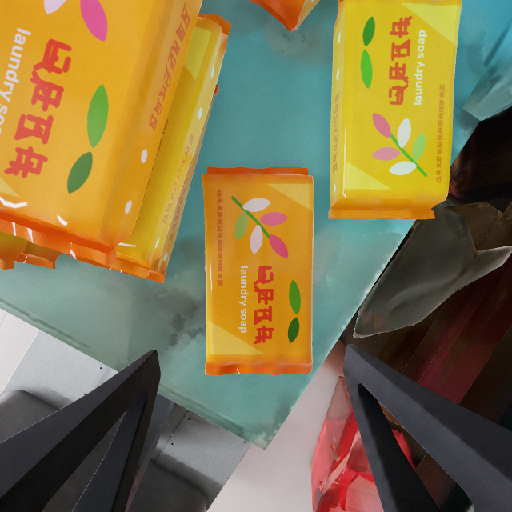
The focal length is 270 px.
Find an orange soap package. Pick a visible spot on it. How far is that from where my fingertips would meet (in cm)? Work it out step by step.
Where the fingertips would meet: at (251, 359), depth ≈ 11.1 cm
Orange soap package: at (271, 233), depth ≈ 14.9 cm
Forward = object depth - fingertip depth = 14.9 - 11.1 = 3.8 cm
Right of the fingertips ≈ 1.1 cm
Down from the fingertips ≈ -5.6 cm
Straight-line distance = sqrt(forward^2 + right^2 + down^2) = sqrt(3.8^2 + 1.1^2 + (-5.6)^2) = 6.9 cm
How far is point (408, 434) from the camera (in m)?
0.659
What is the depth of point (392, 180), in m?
0.149
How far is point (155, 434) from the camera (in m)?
0.443
